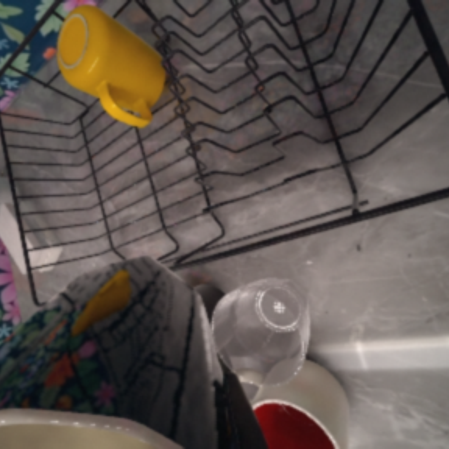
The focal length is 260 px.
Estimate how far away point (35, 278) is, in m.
0.569
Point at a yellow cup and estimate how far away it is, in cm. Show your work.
Pixel: (89, 67)
Opposite edges: (90, 93), (135, 34)
Apparent span = sqrt((135 - 90)^2 + (93 - 34)^2) = 74 px
Actual span ≈ 8.1 cm
Distance = focal length * actual span / apparent span = 260 * 8.1 / 74 = 28.5 cm
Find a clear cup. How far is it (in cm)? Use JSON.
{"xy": [273, 351], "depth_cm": 26.2}
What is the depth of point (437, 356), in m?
0.233
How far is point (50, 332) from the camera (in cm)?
6.9
